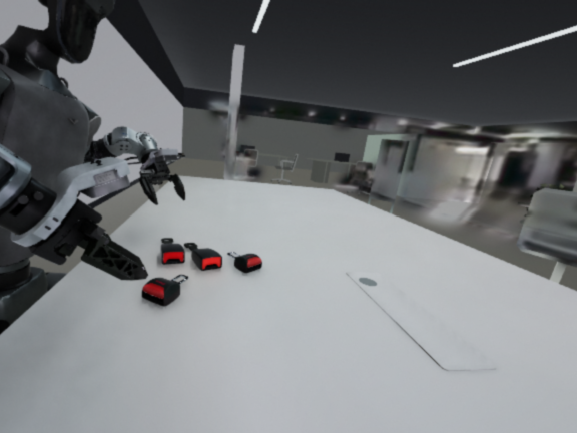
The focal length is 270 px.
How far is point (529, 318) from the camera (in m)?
0.54
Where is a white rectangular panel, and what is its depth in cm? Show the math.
Pixel: (397, 301)
Endpoints: (348, 271), (472, 369)
Span in pixels = sqrt((472 - 348)**2 + (369 - 271)**2) = 158 px
Physical span ~ 28.8 cm
Depth = focal length * physical span / span in pixels = 270 * 28.8 / 158 = 49.2 cm
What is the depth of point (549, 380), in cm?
38.0
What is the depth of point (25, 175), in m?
0.23
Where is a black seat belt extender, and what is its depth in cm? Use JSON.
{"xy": [152, 293], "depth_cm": 45.2}
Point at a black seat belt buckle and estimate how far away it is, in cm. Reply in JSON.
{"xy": [207, 257], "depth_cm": 58.4}
